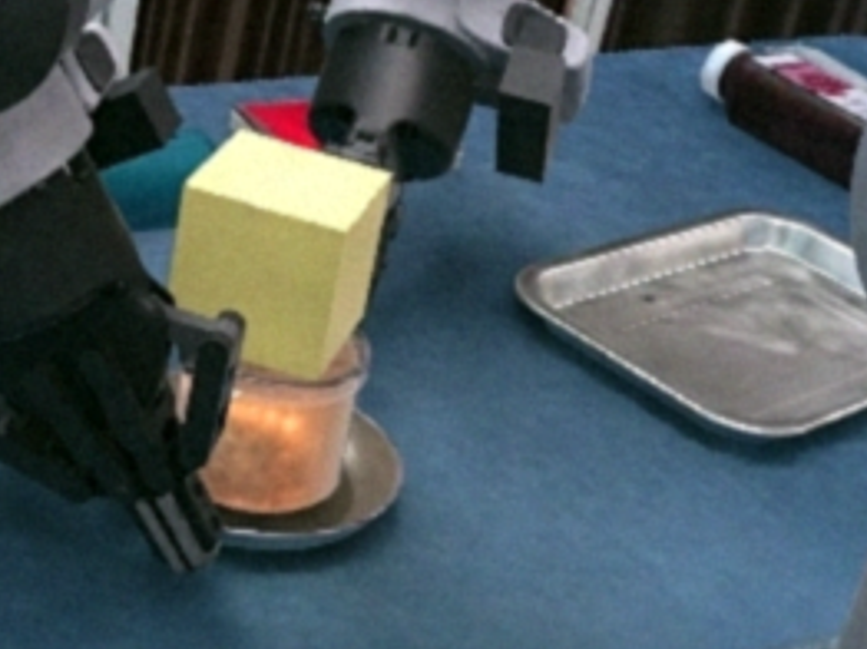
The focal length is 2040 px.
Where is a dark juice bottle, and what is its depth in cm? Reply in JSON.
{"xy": [799, 124], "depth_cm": 134.3}
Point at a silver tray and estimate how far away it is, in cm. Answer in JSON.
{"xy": [746, 316], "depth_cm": 113.9}
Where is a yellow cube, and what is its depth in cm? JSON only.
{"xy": [299, 276], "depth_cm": 82.6}
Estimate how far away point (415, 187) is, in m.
1.211
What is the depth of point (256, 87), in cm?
129.9
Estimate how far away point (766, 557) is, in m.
0.926
